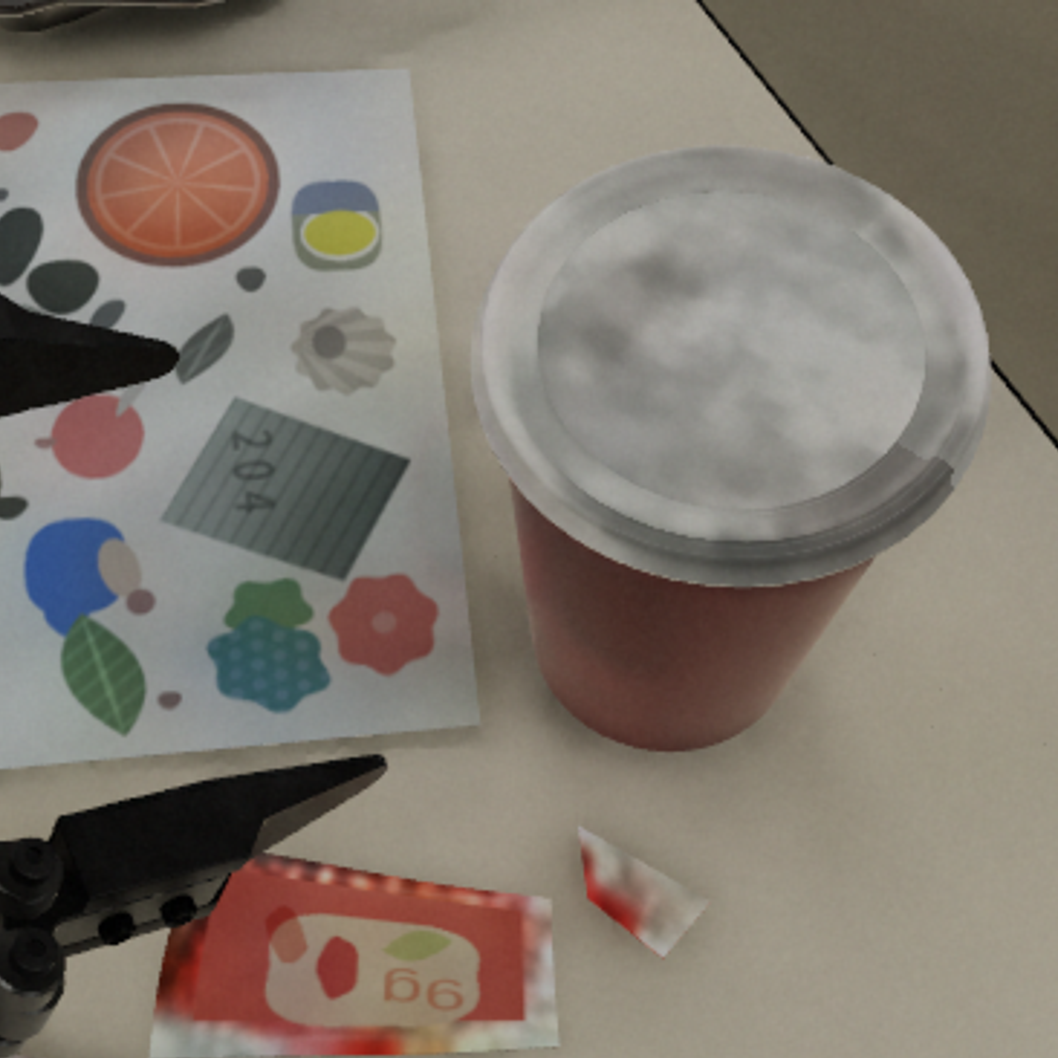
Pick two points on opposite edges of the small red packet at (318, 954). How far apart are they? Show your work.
Real size ≈ 8.7 cm
Edges: (162, 958), (552, 949)
Size in the image = √((552 − 162)² + (958 − 949)²) = 390 px
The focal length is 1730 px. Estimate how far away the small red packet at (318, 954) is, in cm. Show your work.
Distance = focal length × real size ÷ size in the image = 1730 × 8.7 ÷ 390 = 38.6 cm
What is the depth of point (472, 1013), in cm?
37.4
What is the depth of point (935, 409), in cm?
29.6
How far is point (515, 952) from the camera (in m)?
0.380
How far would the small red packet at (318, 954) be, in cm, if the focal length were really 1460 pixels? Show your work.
Distance = focal length × real size ÷ size in the image = 1460 × 8.7 ÷ 390 = 32.6 cm
